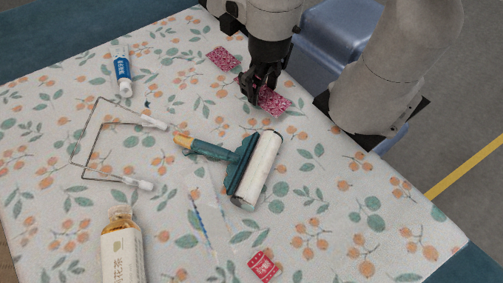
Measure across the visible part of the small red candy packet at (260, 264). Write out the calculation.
Actual size ≈ 5.5 cm
Edge pixels: (251, 256), (275, 279)
Apparent size = √((275 - 251)² + (279 - 256)²) = 33 px
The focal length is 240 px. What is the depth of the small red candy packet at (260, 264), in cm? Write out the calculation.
Distance from the camera = focal length × actual size / apparent size = 240 × 5.5 / 33 = 40.0 cm
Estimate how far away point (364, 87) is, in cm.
45.1
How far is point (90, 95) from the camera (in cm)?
61.1
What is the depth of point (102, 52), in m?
0.677
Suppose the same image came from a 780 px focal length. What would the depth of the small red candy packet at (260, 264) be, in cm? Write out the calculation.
Distance from the camera = focal length × actual size / apparent size = 780 × 5.5 / 33 = 130.0 cm
